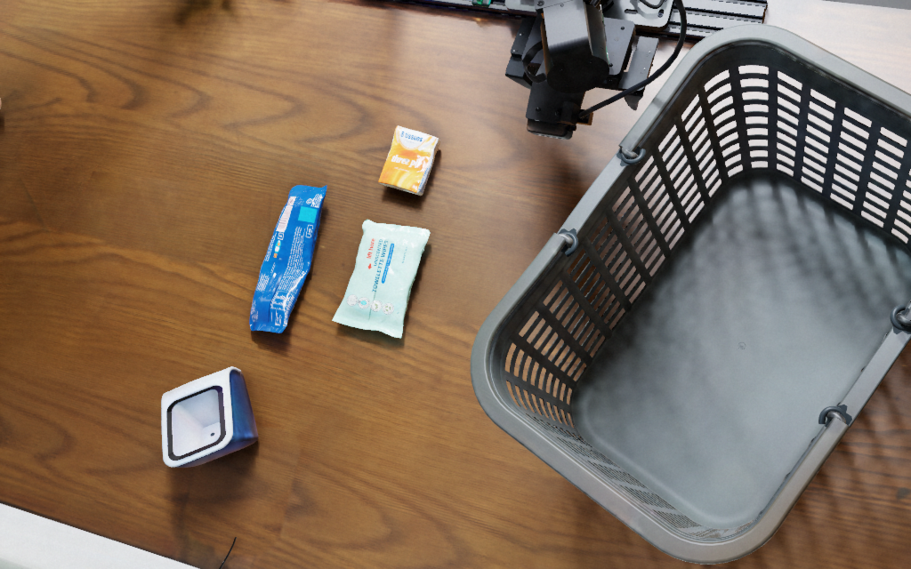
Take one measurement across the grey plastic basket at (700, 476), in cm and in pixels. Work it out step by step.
Real size: about 43.9 cm
Opposite edges: (581, 491), (889, 83)
Size in the image = sqrt((889 - 581)^2 + (491 - 83)^2) = 511 px
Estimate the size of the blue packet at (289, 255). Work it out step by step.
Real size: about 18.6 cm
Opposite edges: (263, 330), (314, 186)
Size in the image = sqrt((314 - 263)^2 + (330 - 186)^2) = 153 px
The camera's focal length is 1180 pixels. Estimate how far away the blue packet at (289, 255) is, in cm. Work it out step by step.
Depth = focal length * real size / size in the image = 1180 * 18.6 / 153 = 143.5 cm
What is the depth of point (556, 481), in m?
1.28
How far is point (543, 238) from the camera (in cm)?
136.3
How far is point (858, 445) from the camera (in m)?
1.21
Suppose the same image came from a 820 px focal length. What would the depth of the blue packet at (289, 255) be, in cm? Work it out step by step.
Depth = focal length * real size / size in the image = 820 * 18.6 / 153 = 99.7 cm
